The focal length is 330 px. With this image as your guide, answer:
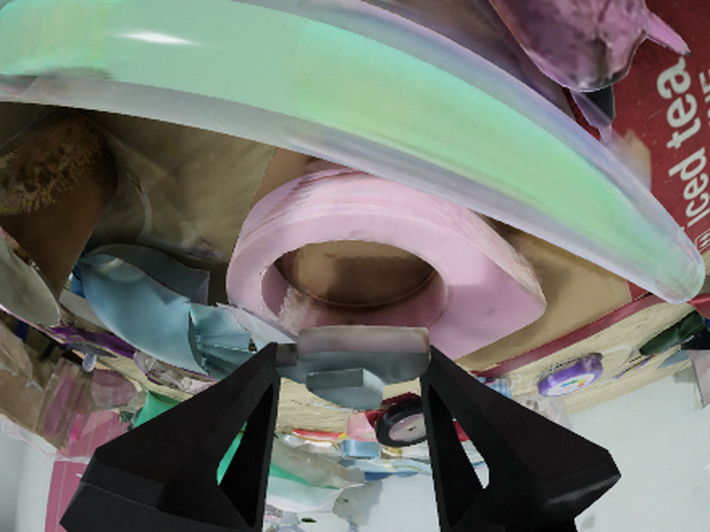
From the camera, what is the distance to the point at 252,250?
9.5 cm

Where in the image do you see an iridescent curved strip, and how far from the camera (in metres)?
[334,108], 0.052 metres

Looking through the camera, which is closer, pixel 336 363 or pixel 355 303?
pixel 336 363

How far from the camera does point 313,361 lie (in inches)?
3.90

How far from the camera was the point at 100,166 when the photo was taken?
0.286ft

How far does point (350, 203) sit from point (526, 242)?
0.08 m

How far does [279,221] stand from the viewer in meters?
0.09

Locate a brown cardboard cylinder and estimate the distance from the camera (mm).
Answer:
(34, 242), 59 mm

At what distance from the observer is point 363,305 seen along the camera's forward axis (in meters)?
0.16

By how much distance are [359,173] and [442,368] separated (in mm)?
64

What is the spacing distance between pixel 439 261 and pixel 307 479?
35.7cm

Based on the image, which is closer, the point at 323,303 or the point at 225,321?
the point at 225,321

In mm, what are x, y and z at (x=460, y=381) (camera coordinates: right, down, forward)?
(28, 31, 79)

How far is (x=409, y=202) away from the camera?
0.300 ft

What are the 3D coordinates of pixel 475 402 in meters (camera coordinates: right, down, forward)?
(0.028, 0.032, 0.068)

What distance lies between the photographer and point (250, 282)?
107mm

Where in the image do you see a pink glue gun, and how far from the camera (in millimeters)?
[578, 31], 44 millimeters

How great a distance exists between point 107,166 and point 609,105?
160 millimetres

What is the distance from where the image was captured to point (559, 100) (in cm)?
7.8
